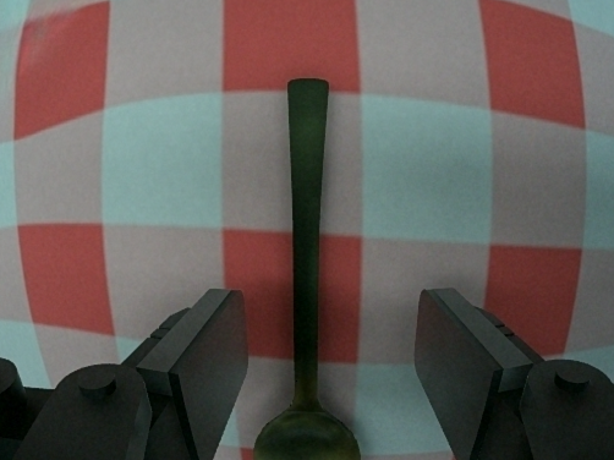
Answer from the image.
(1) Camera-to-spoon at (317, 455) range?
Solution: 105 mm
(2) what depth is point (311, 175) at
Solution: 90 mm
(3) Distance from point (187, 28) to the spoon at (317, 455)?
Solution: 143 mm
